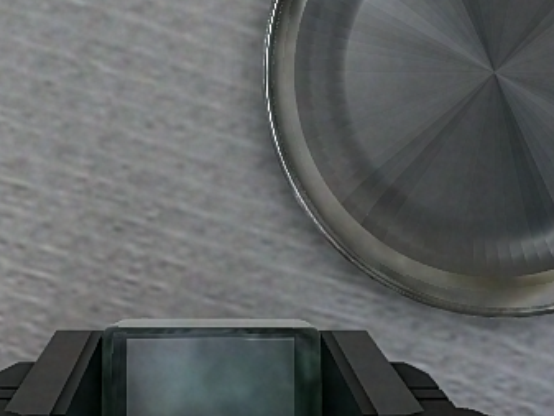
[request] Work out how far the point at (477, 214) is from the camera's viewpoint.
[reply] 265 millimetres
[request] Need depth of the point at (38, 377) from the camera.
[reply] 103 millimetres
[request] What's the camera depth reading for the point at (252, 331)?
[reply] 123 millimetres
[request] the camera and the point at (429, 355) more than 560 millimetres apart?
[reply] no
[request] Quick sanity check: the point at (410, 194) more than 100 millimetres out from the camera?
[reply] yes
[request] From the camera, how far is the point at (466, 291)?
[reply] 257 millimetres
